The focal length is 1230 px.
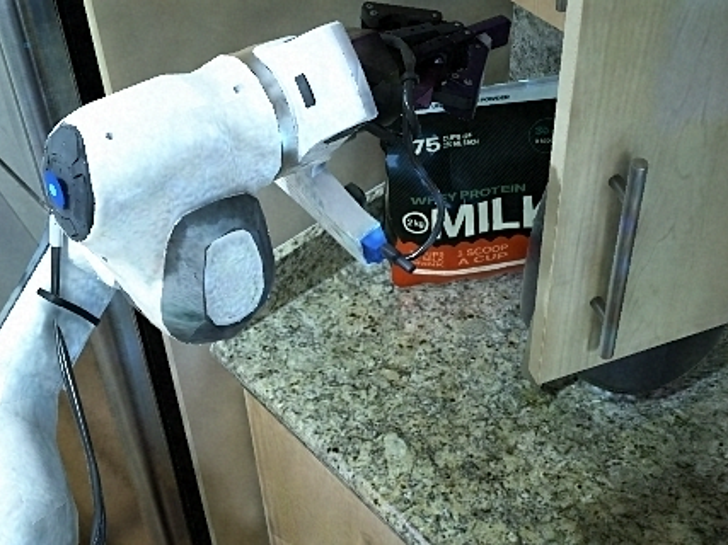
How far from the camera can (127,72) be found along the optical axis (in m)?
1.425

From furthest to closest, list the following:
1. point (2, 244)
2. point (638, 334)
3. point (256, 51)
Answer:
point (2, 244) > point (638, 334) > point (256, 51)

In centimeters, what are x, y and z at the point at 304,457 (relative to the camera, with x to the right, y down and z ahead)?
(-9.1, 28.1, 187.5)

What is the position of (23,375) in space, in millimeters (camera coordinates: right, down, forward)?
(-236, 71, 857)

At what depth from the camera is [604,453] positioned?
5.461 ft

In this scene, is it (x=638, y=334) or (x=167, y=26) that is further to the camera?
(x=167, y=26)

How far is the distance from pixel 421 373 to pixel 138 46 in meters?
0.636

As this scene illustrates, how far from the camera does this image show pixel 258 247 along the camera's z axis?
0.782 meters

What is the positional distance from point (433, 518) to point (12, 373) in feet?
2.833

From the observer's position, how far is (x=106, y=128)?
2.363 feet

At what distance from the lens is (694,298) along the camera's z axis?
1007 mm

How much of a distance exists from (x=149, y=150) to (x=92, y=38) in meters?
0.713

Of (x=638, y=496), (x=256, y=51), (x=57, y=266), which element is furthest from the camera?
(x=638, y=496)

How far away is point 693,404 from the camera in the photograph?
1715mm

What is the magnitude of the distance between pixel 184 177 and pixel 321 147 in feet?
0.311

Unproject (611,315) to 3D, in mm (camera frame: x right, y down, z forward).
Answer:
(187, 33, 927)

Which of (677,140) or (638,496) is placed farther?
(638,496)

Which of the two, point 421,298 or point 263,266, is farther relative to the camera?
point 421,298

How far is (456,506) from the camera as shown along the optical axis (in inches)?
63.65

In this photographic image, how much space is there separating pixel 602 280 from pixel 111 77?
0.705 metres

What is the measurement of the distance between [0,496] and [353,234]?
28.2 centimetres

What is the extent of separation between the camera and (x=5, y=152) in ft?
5.168

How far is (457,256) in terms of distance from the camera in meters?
1.826
